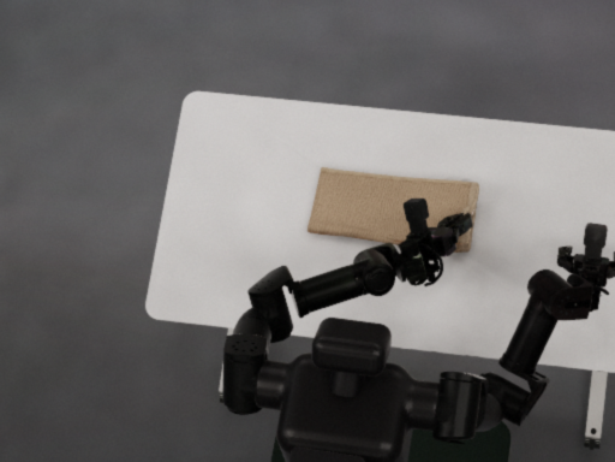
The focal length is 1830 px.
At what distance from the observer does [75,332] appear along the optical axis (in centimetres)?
528.8

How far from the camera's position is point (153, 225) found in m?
5.370

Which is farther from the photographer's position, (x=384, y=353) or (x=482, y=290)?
(x=482, y=290)

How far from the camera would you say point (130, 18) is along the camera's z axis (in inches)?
220.73

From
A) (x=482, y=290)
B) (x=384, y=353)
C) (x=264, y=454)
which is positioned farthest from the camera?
(x=264, y=454)

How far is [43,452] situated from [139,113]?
1055 mm

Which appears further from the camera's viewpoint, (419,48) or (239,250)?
(419,48)

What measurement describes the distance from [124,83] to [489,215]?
155.0 centimetres

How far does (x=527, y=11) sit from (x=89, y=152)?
1.372 metres

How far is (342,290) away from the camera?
162.03 inches

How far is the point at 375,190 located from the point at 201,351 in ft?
3.295

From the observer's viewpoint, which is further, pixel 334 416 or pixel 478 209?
pixel 478 209

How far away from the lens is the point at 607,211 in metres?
4.385

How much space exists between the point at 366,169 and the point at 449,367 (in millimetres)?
860

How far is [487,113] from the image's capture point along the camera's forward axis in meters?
5.359

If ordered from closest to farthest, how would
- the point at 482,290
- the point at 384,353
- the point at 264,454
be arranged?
the point at 384,353, the point at 482,290, the point at 264,454

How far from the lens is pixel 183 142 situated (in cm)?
457.1

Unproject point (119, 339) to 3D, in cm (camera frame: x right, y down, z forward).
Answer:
(-54.0, 31.2, 526.5)

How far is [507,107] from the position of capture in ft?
17.577

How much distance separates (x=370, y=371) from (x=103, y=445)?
1.698 meters

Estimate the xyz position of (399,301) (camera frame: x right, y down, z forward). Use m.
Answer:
(0.219, 0.168, 4.373)

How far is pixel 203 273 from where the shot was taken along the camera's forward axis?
4.453 metres

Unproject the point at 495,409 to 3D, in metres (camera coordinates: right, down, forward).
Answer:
(0.400, 0.379, 3.897)
